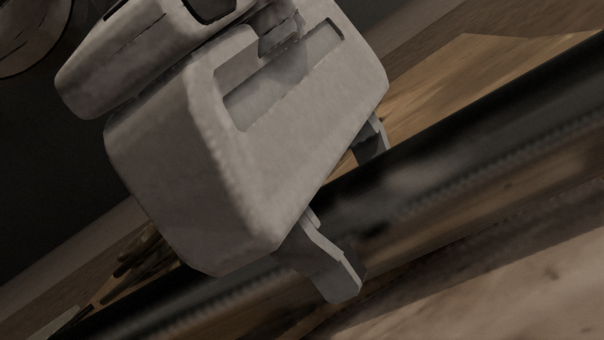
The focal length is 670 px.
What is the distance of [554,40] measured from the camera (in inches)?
22.07

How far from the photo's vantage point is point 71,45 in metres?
0.386

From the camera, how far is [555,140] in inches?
10.43

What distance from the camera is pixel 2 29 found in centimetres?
27.3

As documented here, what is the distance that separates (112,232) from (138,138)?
5.521 ft

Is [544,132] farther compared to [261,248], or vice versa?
[544,132]

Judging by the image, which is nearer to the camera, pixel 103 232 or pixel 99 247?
pixel 99 247

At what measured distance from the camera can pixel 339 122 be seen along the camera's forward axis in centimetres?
31.7

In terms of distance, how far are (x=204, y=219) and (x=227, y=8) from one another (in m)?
0.079

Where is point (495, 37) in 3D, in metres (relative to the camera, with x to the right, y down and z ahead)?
(0.217, -0.149, 0.757)

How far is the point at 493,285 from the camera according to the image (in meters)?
0.286

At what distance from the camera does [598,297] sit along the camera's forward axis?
0.234 metres

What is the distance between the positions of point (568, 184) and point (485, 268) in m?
0.054

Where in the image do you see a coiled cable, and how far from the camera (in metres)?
(148,249), 0.724 metres

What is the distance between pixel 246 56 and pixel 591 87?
133 millimetres

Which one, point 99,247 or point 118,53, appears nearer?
point 118,53

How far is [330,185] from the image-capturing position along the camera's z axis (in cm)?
33.5

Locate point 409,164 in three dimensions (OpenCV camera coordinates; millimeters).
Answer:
(48, -2, 301)
